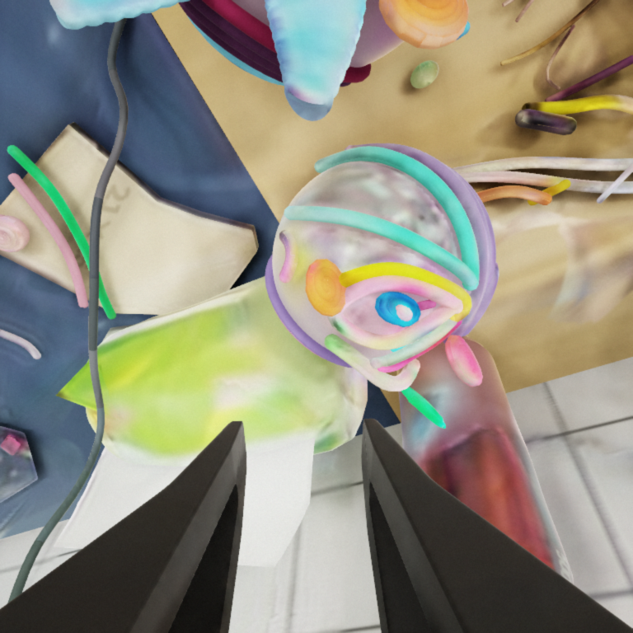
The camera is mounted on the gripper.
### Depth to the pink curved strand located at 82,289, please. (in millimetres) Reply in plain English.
Seen from the camera, the pink curved strand located at 82,289 lies at a depth of 313 millimetres.

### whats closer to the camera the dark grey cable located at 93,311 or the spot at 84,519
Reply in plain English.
Of the dark grey cable located at 93,311 and the spot at 84,519, the lower depth value goes to the dark grey cable located at 93,311.

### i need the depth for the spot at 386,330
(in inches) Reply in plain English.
The camera sees the spot at 386,330 at a depth of 7.8 inches.

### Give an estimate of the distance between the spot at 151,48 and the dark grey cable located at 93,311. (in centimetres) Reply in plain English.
The spot at 151,48 and the dark grey cable located at 93,311 are 13.5 centimetres apart.

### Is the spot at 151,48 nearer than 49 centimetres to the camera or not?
Yes

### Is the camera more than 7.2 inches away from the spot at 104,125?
Yes

